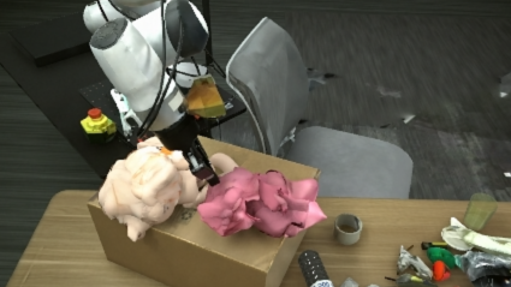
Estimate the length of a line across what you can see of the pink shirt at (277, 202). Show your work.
True size ≈ 26.6 cm
Edges: (204, 201), (317, 203)
Size in the image = √((317 − 204)² + (203 − 201)²) = 113 px
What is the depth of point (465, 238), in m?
1.294
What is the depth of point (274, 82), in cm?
151.9
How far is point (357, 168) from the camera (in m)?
1.750
